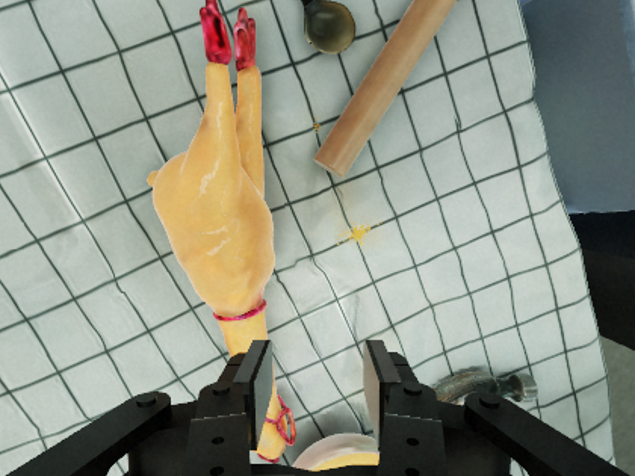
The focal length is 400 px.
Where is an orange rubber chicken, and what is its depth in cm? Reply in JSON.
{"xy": [221, 174], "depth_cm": 22.8}
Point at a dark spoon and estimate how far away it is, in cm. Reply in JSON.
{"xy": [330, 21], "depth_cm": 28.9}
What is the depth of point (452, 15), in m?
0.305
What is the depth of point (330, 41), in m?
0.289
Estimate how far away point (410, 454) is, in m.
0.075
